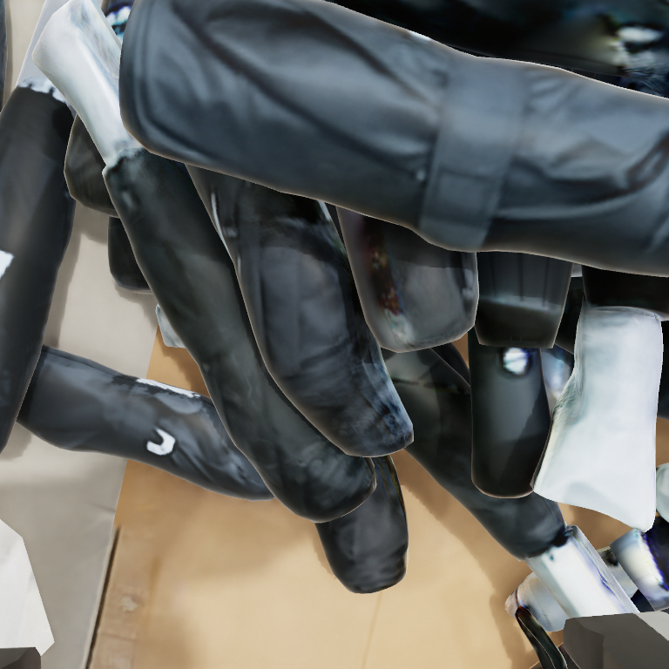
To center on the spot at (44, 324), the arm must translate left.
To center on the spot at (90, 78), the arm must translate left.
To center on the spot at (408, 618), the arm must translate right.
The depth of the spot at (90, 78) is 250 millimeters.
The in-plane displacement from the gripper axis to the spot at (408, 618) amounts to 81 millimeters right and 154 millimeters down.
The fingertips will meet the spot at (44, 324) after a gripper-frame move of 151 millimeters left, 58 millimeters up and 250 millimeters forward.
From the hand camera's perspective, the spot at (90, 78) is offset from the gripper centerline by 171 millimeters up.
